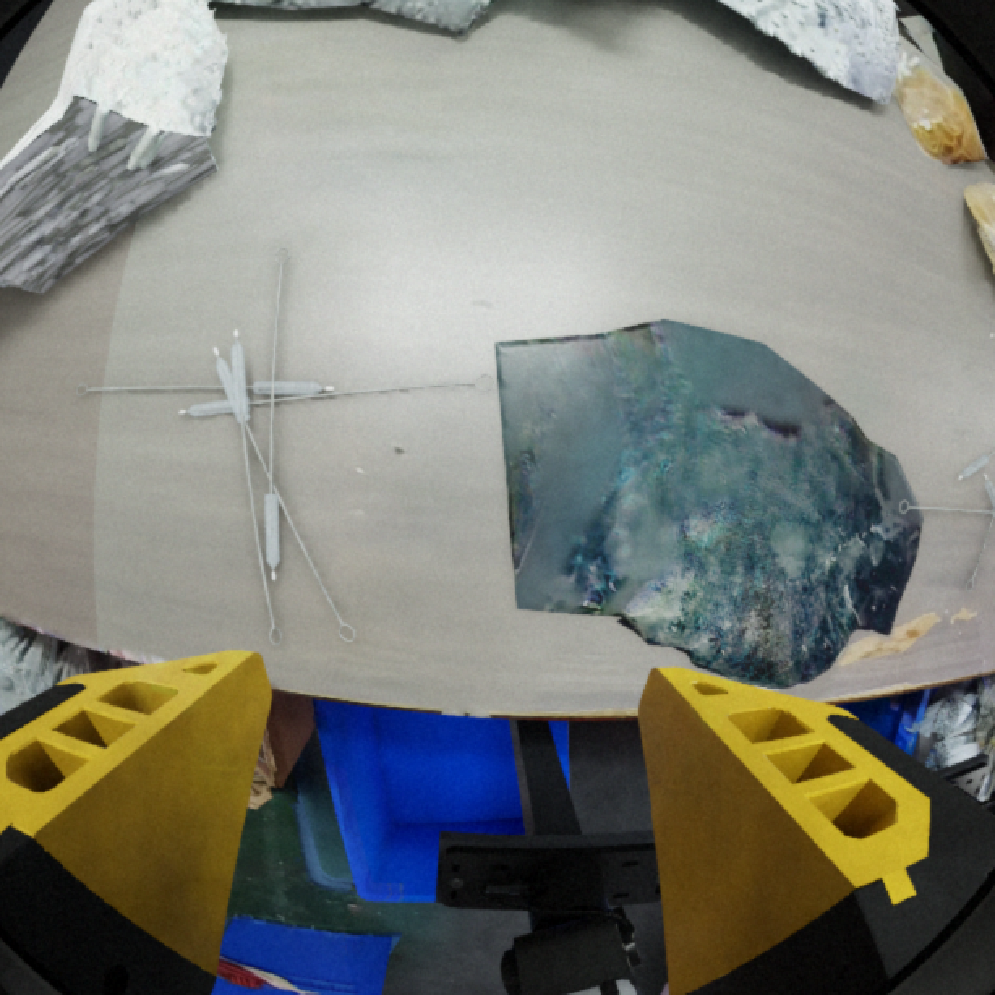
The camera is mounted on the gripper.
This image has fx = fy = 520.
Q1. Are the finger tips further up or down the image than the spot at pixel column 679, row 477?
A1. The finger tips are further down in the image.

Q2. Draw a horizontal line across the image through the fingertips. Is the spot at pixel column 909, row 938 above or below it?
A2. In the image, the spot at pixel column 909, row 938 is below the fingertips.

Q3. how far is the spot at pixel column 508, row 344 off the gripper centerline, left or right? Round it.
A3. Probably 1 inch right.

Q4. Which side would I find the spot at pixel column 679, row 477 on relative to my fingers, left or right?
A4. Right, judging by the image.

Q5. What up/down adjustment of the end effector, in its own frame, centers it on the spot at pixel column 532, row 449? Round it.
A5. You'd move 2 inches down.

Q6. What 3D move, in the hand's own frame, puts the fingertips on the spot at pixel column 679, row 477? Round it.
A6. You'd move 6 inches right, 3 inches down and 10 inches forward.

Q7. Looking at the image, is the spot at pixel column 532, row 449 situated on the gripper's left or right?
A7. right

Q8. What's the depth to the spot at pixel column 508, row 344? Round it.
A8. Close to 14 inches.

